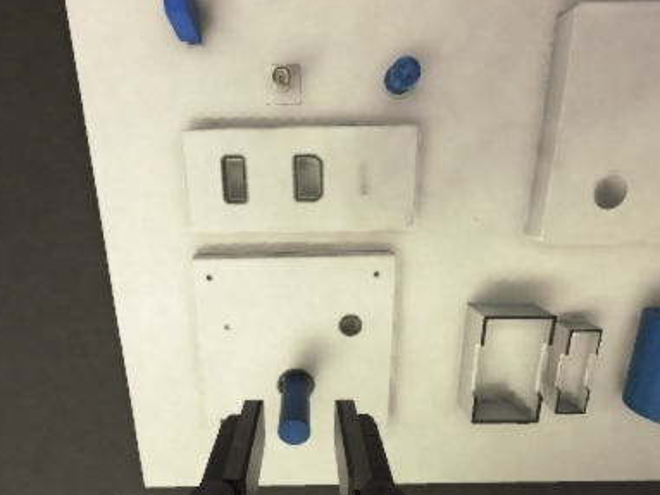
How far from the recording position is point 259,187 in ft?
0.601

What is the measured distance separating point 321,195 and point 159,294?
10.7 cm

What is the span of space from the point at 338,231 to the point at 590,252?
0.140m

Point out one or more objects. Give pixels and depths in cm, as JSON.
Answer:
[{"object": "small blue block", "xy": [185, 7], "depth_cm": 15.1}]

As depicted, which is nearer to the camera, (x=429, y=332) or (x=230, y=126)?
(x=230, y=126)

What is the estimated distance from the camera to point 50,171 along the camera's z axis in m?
0.188

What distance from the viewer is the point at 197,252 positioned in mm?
196

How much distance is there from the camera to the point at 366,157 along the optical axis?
0.606 feet

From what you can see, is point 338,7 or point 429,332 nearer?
point 338,7

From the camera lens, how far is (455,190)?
200 millimetres

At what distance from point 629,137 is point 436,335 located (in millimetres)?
134

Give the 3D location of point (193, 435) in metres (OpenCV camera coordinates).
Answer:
(-0.088, 0.121, 0.219)

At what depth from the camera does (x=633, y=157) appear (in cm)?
19.0

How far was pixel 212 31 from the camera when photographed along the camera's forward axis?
0.176m

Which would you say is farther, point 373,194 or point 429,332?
point 429,332

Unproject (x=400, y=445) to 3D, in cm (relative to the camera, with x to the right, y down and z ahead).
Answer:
(4.4, 12.9, 23.0)

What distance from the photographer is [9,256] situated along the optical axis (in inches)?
7.67

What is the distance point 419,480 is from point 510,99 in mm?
235
